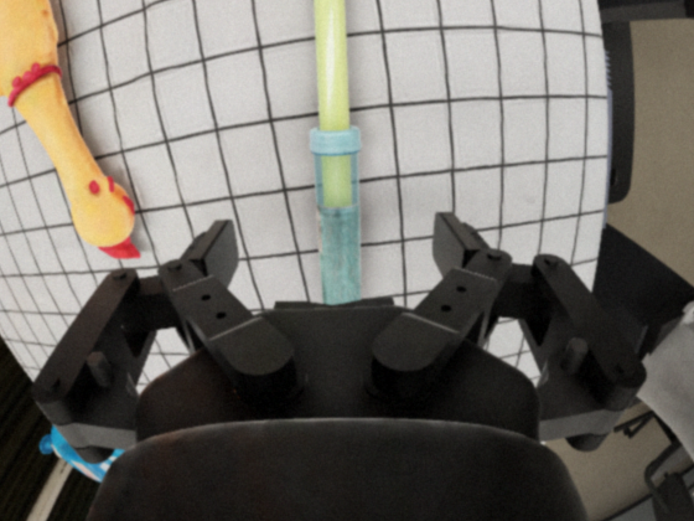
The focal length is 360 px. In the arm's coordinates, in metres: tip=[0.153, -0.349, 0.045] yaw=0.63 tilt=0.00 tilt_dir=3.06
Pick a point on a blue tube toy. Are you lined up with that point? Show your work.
Blue tube toy: pixel (342, 237)
Where the gripper would land: (334, 191)
Error right in the image ~ 0.005 m
Error up in the image ~ -0.029 m
Image right, in the arm's axes = (cos(yaw), sin(yaw)) = (cos(0.63), sin(0.63)) = (0.808, 0.589)
Image up, in the arm's axes = (-sin(yaw), cos(yaw)) = (-0.589, 0.808)
Move = error right * image right + error up * image up = 0.005 * (0.808, 0.589) + (-0.029) * (-0.589, 0.808) = (0.021, -0.020) m
New position = tip + move = (0.153, -0.349) + (0.021, -0.020) = (0.174, -0.369) m
Length of the move = sqrt(0.021**2 + (-0.020)**2) = 0.029 m
Lined up (within 0.02 m)? 0.029 >= 0.02, so no
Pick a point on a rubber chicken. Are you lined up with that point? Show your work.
Rubber chicken: pixel (11, 27)
Where the gripper would land: (334, 191)
Error right in the image ~ -0.202 m
Error up in the image ~ 0.132 m
Image right, in the arm's axes = (cos(yaw), sin(yaw)) = (cos(0.63), sin(0.63)) = (0.808, 0.589)
Image up, in the arm's axes = (-sin(yaw), cos(yaw)) = (-0.589, 0.808)
Move = error right * image right + error up * image up = -0.202 * (0.808, 0.589) + 0.132 * (-0.589, 0.808) = (-0.241, -0.012) m
New position = tip + move = (0.153, -0.349) + (-0.241, -0.012) = (-0.088, -0.361) m
Length of the move = sqrt((-0.241)**2 + (-0.012)**2) = 0.241 m
Lined up (within 0.02 m)? 0.241 >= 0.02, so no
